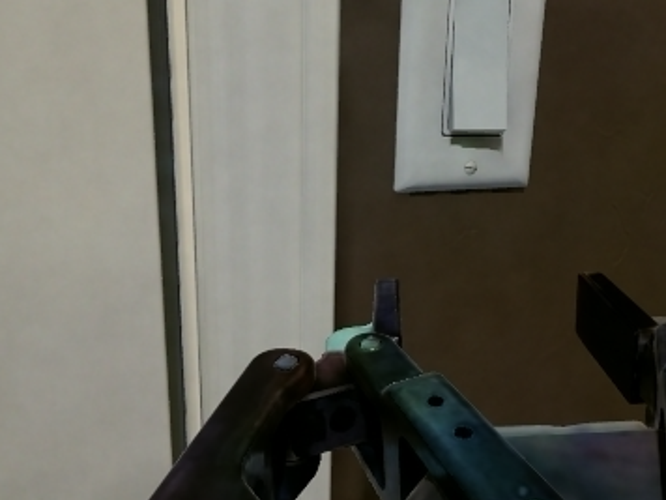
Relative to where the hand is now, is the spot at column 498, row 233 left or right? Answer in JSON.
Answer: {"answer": "right"}
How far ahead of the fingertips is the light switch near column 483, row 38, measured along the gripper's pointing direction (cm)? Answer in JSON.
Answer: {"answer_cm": 8.7}
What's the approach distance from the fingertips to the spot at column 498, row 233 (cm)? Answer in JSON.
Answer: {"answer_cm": 9.9}
